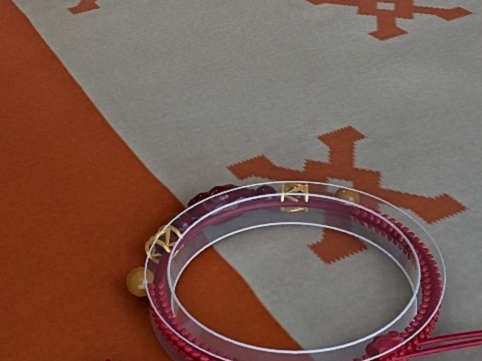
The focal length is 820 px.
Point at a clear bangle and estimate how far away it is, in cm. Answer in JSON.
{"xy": [264, 207], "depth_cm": 19.0}
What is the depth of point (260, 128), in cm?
23.2
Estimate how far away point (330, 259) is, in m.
0.181
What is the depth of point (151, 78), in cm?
26.5
